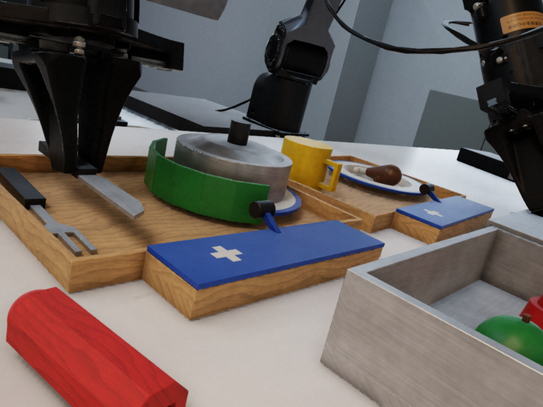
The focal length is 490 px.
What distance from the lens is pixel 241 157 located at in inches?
14.05

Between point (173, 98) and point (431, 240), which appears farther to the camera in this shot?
point (173, 98)

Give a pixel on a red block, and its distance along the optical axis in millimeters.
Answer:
[72, 333], 157 millimeters

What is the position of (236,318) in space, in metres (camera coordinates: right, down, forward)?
(-0.017, 0.056, 0.235)

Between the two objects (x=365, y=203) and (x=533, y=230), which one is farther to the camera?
(x=365, y=203)

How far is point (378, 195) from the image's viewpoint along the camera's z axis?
54.2 cm

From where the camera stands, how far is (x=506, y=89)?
35.9 cm

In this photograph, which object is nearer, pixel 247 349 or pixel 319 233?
pixel 247 349

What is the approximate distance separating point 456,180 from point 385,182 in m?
0.272

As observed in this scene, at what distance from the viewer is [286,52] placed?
763 millimetres

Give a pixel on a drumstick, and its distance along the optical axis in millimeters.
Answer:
(381, 175), 571 millimeters

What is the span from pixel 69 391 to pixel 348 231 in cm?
22.4

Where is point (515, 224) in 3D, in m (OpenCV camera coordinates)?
(0.170, 0.015, 0.339)

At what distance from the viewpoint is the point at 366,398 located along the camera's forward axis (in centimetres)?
19.9

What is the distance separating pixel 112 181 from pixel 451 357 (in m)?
0.287

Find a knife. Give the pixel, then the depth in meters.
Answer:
[113, 194], 0.279 meters

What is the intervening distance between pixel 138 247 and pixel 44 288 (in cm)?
6.3

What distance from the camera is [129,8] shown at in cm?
29.3

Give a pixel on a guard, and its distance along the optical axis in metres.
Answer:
[219, 196], 0.333 metres

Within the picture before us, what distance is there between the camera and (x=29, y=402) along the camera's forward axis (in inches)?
6.20

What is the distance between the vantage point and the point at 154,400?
0.460 ft
